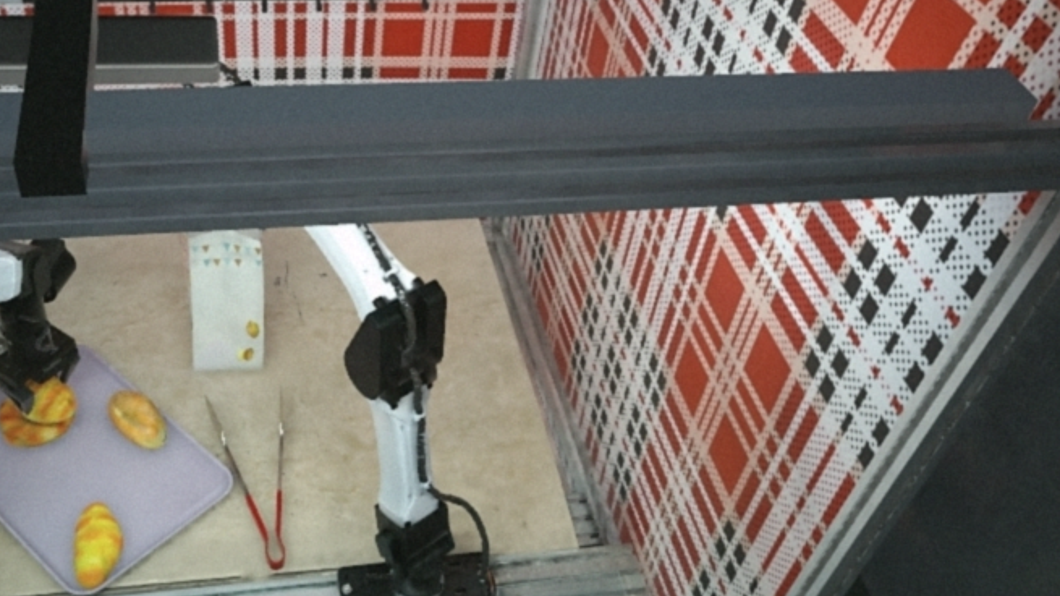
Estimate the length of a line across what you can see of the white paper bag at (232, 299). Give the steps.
Physical span ≈ 10.5 cm
Endpoints: (189, 301), (263, 298)
Span in pixels = sqrt((263 - 189)^2 + (301 - 298)^2) = 74 px
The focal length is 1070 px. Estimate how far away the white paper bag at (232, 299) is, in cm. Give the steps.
Depth = focal length * physical span / span in pixels = 1070 * 10.5 / 74 = 151.8 cm
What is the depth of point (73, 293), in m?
1.734
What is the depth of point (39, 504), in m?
1.450
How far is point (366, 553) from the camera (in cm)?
144.5
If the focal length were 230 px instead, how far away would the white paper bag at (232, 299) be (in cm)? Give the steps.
Depth = focal length * physical span / span in pixels = 230 * 10.5 / 74 = 32.6 cm
